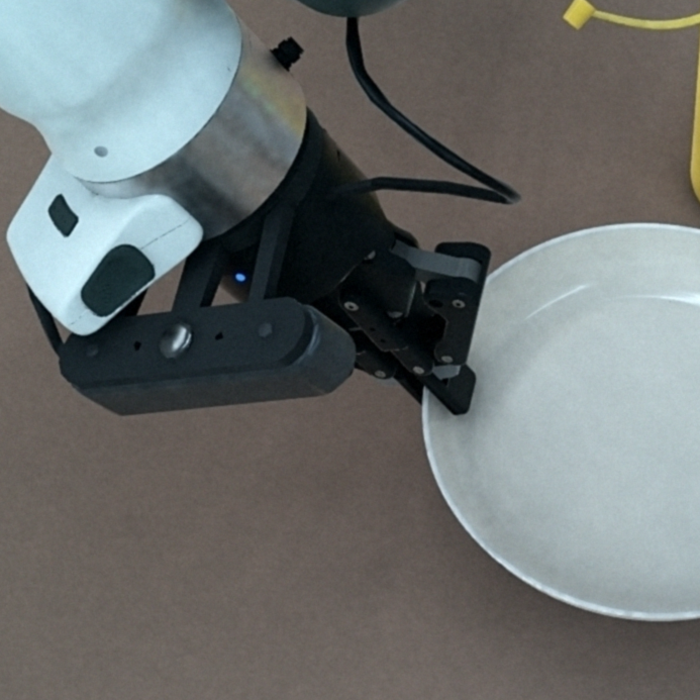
Depth-wise, of the spot at pixel (21, 255) and the spot at pixel (628, 143), the nearer is the spot at pixel (21, 255).
The estimated depth of the spot at pixel (694, 474) from the camera is 1.16 meters.
The depth at the spot at pixel (193, 417) is 1.26 meters.
